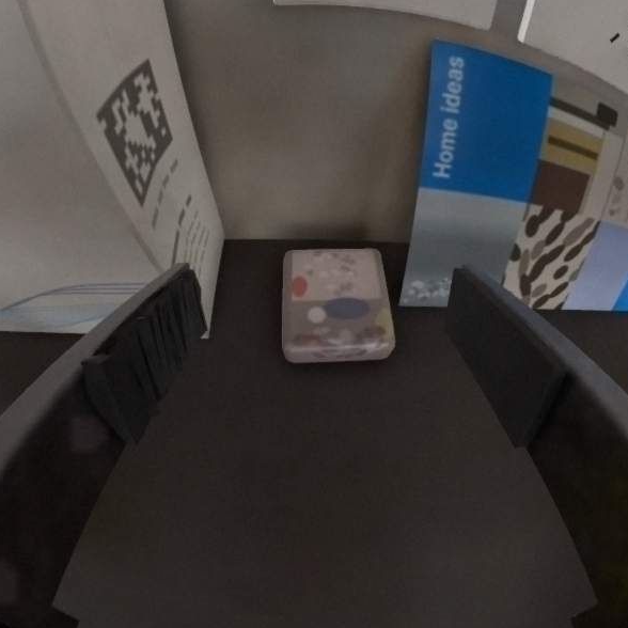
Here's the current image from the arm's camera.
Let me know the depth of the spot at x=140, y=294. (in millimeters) About 63 mm.
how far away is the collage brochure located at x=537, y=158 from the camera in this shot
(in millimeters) About 114 mm from the camera.
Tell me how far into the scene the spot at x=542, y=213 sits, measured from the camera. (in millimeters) Around 132 mm.
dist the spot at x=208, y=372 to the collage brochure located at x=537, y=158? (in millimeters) Just about 199 mm.
